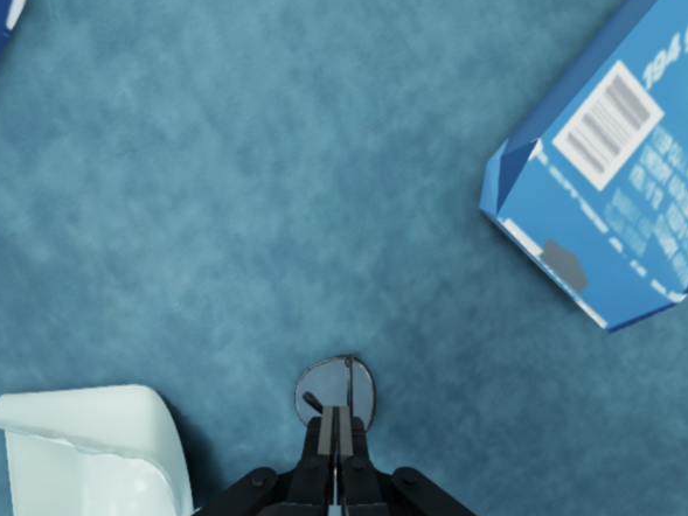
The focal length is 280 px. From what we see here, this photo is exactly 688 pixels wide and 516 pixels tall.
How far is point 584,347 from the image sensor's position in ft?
0.582

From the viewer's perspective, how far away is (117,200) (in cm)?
16.4

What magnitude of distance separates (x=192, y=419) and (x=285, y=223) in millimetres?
137

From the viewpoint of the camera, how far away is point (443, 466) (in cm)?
18.2

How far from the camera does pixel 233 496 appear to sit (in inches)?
3.63

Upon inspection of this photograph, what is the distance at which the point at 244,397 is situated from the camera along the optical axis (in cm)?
17.5

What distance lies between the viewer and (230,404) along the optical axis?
17.5cm

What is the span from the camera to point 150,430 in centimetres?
15.6

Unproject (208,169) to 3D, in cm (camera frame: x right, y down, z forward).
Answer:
(-7.8, -5.1, 16.4)

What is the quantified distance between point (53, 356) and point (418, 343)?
0.225 metres

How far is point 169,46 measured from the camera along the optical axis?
0.520ft

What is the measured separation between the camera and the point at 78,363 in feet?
0.562

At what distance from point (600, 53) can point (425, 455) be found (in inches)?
9.26

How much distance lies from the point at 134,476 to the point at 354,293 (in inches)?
7.21

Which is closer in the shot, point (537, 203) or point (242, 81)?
point (537, 203)

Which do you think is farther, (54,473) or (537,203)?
(54,473)

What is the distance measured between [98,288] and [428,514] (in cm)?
20.1

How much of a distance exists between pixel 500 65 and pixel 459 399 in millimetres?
199

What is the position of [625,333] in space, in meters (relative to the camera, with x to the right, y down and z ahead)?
(0.174, 0.047, 0.177)

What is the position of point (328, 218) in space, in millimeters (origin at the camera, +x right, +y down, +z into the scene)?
(-9, -23, 168)

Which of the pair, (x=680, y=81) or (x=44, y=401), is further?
(x=44, y=401)
